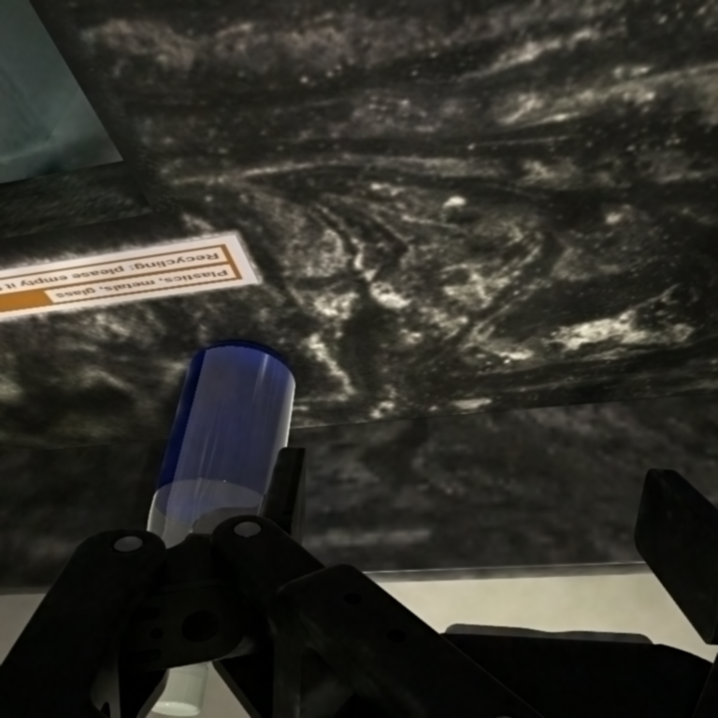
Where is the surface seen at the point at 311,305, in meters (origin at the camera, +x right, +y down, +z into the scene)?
(-0.025, -0.028, 0.340)

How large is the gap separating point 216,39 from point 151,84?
1.30 inches

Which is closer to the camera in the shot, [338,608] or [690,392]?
[338,608]

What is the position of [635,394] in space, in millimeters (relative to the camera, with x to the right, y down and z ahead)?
(166, 22, 388)

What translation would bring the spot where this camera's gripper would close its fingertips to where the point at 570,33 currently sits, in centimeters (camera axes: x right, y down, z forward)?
(4.6, -14.4, 5.6)

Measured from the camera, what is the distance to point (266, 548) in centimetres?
10.5

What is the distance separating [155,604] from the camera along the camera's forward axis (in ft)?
0.337

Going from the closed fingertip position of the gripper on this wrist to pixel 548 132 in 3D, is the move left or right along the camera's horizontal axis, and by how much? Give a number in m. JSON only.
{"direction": "right", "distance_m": 0.047}

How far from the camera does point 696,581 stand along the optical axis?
13.1 cm

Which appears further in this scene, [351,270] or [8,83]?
[8,83]

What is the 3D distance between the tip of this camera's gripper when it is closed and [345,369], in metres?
0.218

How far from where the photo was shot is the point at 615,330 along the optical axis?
0.344 meters

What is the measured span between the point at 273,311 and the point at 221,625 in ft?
0.817

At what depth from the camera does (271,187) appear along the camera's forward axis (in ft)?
0.927

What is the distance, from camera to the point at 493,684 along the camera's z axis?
74 millimetres

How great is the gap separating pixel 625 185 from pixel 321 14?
0.143 meters

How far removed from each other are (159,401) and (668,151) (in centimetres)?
32.0

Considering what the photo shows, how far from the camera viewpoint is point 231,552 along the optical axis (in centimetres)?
10.4

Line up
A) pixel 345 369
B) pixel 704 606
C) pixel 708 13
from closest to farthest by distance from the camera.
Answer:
pixel 704 606
pixel 708 13
pixel 345 369

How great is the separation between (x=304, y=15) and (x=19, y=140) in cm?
33.5

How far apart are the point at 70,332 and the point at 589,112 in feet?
0.954

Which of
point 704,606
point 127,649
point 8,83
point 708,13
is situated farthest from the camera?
point 8,83

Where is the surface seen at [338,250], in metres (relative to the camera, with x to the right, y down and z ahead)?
(-0.010, -0.052, 0.309)

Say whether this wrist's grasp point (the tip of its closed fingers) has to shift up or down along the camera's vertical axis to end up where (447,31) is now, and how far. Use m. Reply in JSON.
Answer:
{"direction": "up", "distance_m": 0.145}

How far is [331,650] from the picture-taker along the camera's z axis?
8.2cm

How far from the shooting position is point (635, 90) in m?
0.240

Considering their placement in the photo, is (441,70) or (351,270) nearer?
(441,70)
